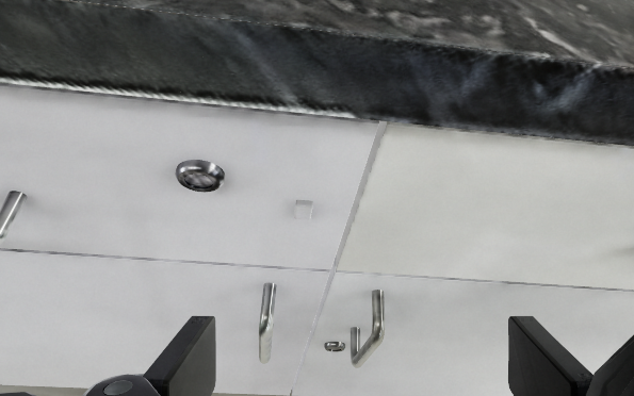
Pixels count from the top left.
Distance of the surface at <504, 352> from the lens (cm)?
50.7
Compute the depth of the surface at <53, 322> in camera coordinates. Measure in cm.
45.1
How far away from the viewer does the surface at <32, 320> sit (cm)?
45.0
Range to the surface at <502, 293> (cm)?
34.5
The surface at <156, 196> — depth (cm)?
23.8
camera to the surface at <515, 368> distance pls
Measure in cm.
13.2
